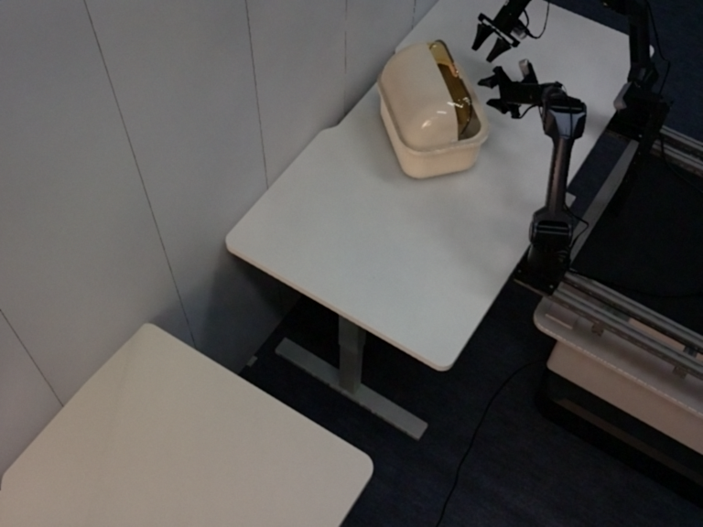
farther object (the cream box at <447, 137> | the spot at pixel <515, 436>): The spot at pixel <515, 436>.
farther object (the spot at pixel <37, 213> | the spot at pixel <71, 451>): The spot at pixel <71, 451>.
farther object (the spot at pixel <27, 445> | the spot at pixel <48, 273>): The spot at pixel <27, 445>.
